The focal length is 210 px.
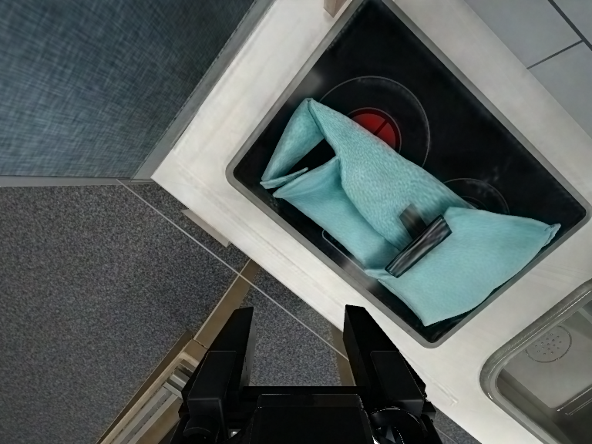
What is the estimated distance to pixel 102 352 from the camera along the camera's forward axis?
0.880m

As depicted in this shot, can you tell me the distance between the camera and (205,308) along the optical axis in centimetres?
82.1

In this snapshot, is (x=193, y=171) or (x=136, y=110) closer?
(x=193, y=171)

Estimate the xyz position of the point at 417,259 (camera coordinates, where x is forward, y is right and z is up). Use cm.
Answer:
(17.3, 10.1, -3.1)

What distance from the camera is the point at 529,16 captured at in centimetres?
14.2

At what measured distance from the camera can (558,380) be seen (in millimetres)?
287

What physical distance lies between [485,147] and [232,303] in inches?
14.67

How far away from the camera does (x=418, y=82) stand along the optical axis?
16.8cm

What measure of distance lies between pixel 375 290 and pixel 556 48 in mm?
224

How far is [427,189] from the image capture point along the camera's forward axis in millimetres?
172

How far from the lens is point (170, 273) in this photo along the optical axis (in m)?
0.797

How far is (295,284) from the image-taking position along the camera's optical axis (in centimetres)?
21.1

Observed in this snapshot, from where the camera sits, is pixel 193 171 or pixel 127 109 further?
pixel 127 109

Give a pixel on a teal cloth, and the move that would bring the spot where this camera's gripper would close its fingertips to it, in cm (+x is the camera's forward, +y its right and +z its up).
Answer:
(371,189), offset (4.2, 5.6, 9.2)

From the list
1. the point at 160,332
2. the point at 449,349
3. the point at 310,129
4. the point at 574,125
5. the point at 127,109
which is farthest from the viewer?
the point at 160,332

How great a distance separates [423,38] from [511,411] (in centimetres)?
37.5

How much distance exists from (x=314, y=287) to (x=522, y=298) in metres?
0.204

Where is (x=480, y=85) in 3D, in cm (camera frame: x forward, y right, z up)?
(17.1, 15.2, 11.2)
